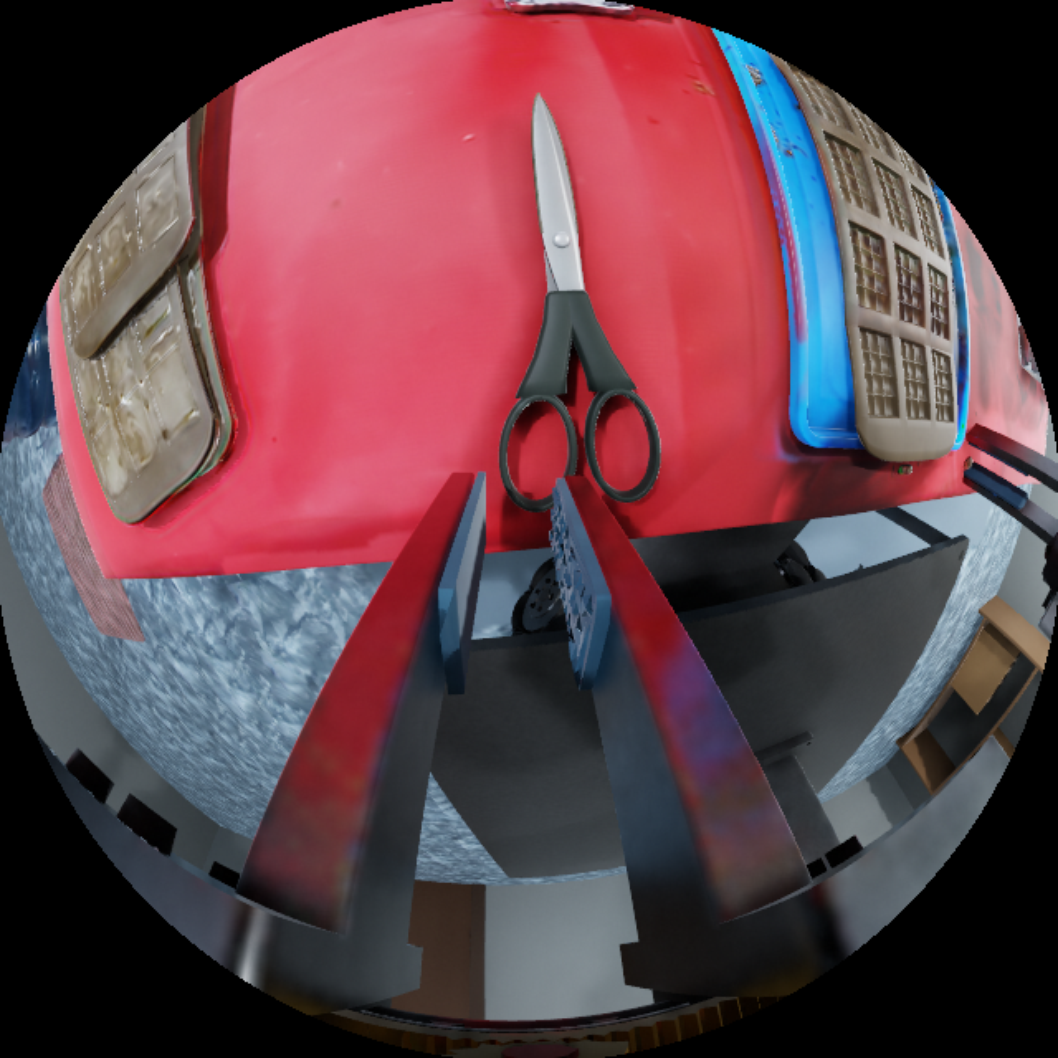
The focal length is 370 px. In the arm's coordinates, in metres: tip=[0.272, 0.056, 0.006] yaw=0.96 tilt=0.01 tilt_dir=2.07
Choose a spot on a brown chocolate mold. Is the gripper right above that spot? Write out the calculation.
Brown chocolate mold: pixel (891, 326)
Where the gripper would land: (517, 482)
Gap right in the image ≈ 0.154 m
Gap up in the image ≈ 0.086 m
Image right, in the arm's axes = (cos(yaw), sin(yaw)) = (cos(0.96), sin(0.96)) = (0.574, 0.819)
Image up, in the arm's axes = (-sin(yaw), cos(yaw)) = (-0.819, 0.574)
Move = gap right * image right + gap up * image up = 0.154 * (0.574, 0.819) + 0.086 * (-0.819, 0.574) = (0.018, 0.175) m
Goal = tip + move = (0.272, 0.056) + (0.018, 0.175) = (0.290, 0.231) m
Length of the move = sqrt(0.018^2 + 0.175^2) = 0.176 m
Lined up (within 0.02 m)? 0.176 >= 0.02, so no
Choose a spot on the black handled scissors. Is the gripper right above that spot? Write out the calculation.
Black handled scissors: pixel (569, 290)
Where the gripper would land: (517, 482)
Gap right in the image ≈ 0.012 m
Gap up in the image ≈ 0.061 m
Image right, in the arm's axes = (cos(yaw), sin(yaw)) = (cos(0.96), sin(0.96)) = (0.574, 0.819)
Image up, in the arm's axes = (-sin(yaw), cos(yaw)) = (-0.819, 0.574)
Move = gap right * image right + gap up * image up = 0.012 * (0.574, 0.819) + 0.061 * (-0.819, 0.574) = (-0.043, 0.045) m
Goal = tip + move = (0.272, 0.056) + (-0.043, 0.045) = (0.229, 0.101) m
Length of the move = sqrt((-0.043)^2 + 0.045^2) = 0.062 m
Lined up (within 0.02 m)? 0.062 >= 0.02, so no
